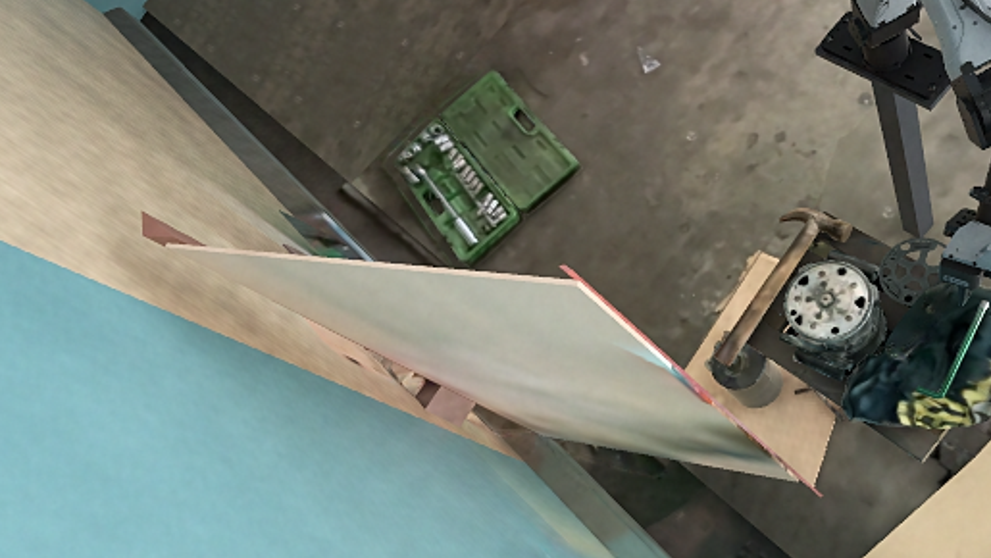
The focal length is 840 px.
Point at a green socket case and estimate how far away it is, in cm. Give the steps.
Pixel: (457, 179)
Endpoints: (429, 216), (537, 117)
Size in the image = sqrt((537 - 429)^2 + (216 - 117)^2) = 147 px
Physical size ≈ 39.5 cm
Distance from the camera = focal length * physical size / size in the image = 840 * 39.5 / 147 = 225.7 cm
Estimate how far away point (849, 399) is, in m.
1.057
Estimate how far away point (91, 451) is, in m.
0.662
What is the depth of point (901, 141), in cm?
139.1
